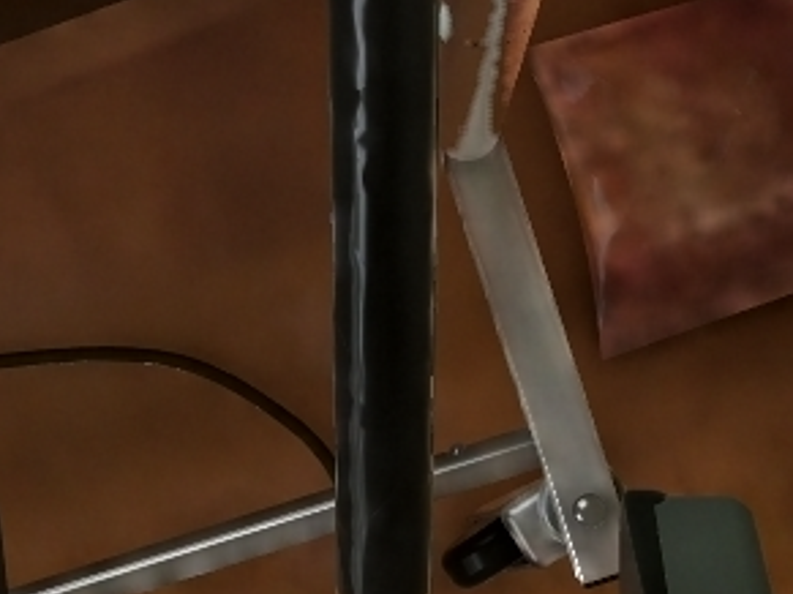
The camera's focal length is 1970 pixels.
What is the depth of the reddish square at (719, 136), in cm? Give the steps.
Real size ≈ 13.3 cm
Edges: (676, 6), (774, 299)
Apparent size = √((774 − 676)² + (299 − 6)²) = 309 px
Depth = focal length × real size / apparent size = 1970 × 13.3 / 309 = 84.8 cm
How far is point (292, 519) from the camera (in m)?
0.752
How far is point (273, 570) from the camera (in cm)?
87.7
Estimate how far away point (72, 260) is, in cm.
87.2
